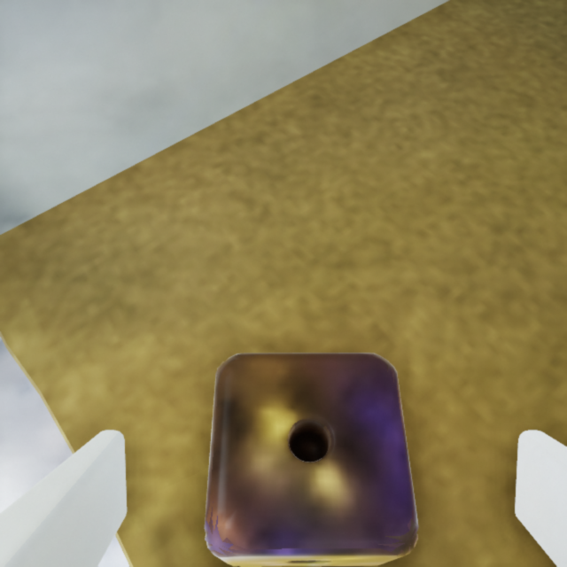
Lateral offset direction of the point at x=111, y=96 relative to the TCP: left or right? Relative to my fingers, the point at x=111, y=96 is on my left.
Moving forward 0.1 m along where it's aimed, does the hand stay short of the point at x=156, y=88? no
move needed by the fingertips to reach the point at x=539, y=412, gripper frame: The arm brings its fingertips to the point at x=539, y=412 by translating the gripper 0.060 m to the right, 0.002 m up and 0.028 m forward.
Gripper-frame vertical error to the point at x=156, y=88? The gripper's vertical error to the point at x=156, y=88, expressed in its own frame, is 0.098 m up.
